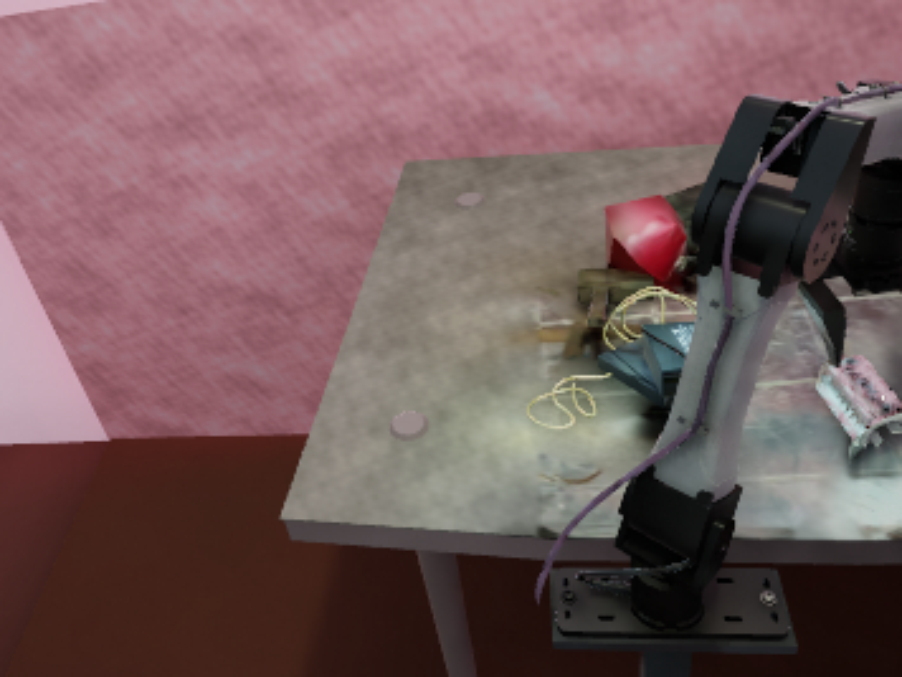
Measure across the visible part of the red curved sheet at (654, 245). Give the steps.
Physical span ≈ 11.1 cm
Endpoints: (605, 245), (689, 245)
Span in the image = 689 - 605 = 84 px
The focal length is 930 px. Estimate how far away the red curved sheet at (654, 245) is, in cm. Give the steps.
Distance = focal length * physical span / span in the image = 930 * 11.1 / 84 = 122.9 cm
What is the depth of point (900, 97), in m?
0.786
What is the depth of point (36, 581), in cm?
207.4
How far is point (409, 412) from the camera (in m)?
1.156
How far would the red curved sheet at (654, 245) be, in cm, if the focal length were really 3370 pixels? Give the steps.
Distance = focal length * physical span / span in the image = 3370 * 11.1 / 84 = 445.3 cm
